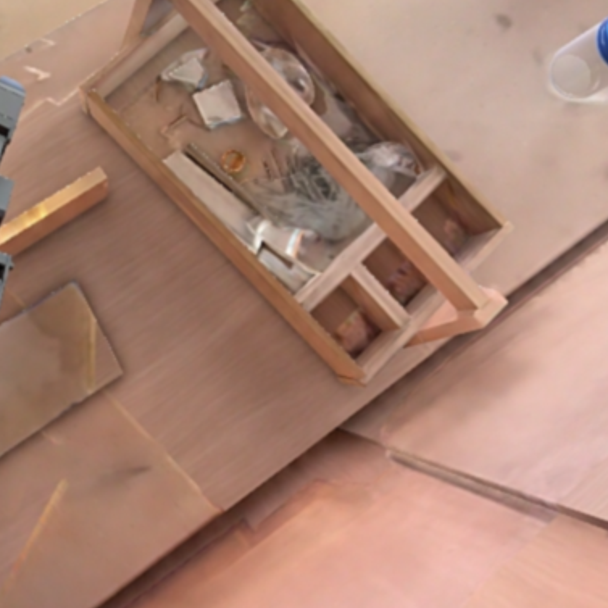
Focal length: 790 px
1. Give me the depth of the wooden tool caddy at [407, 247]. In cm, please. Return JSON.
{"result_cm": 84.4}
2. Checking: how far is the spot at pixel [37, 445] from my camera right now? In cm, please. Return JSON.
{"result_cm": 90.7}
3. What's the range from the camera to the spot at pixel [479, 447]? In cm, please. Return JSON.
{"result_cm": 75.5}
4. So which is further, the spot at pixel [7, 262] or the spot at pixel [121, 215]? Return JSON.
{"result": "spot at pixel [121, 215]"}
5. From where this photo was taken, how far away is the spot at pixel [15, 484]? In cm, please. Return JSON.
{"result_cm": 89.9}
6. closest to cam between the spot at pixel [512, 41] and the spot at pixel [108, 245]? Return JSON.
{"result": "spot at pixel [108, 245]"}
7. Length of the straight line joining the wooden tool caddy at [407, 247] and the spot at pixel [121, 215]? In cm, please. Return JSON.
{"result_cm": 35.0}
